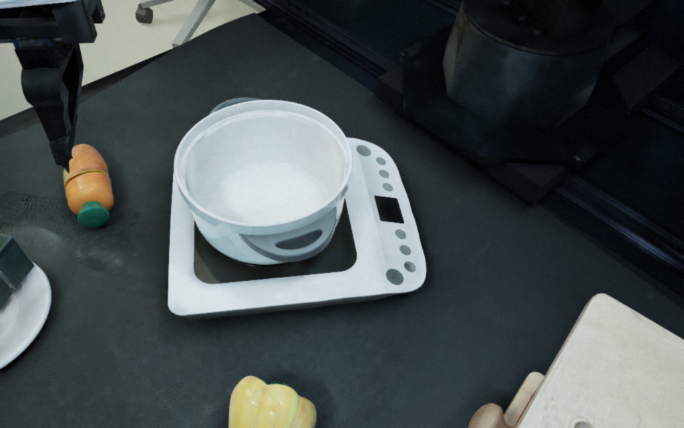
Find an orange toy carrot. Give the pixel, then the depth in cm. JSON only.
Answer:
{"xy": [83, 194], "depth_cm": 39.3}

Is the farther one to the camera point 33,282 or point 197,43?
point 197,43

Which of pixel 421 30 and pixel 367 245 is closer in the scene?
pixel 367 245

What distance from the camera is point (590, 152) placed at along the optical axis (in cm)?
42.8

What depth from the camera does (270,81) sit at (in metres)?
0.54

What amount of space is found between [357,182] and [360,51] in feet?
0.67

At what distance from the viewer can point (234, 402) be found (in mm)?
286

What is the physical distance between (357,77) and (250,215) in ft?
0.80

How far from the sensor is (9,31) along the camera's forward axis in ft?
0.86

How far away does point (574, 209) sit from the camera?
447 mm

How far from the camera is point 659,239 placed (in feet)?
1.33

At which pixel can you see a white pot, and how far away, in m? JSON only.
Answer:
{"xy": [252, 176], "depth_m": 0.403}

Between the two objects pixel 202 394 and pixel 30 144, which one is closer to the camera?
pixel 202 394

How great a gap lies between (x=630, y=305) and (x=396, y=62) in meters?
0.32

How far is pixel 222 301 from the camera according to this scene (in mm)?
337

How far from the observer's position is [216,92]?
1.717 feet

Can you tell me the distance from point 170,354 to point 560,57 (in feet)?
1.17

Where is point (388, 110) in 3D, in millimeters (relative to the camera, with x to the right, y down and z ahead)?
(47, -104, 518)

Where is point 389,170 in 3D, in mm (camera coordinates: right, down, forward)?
(39, -36, 429)
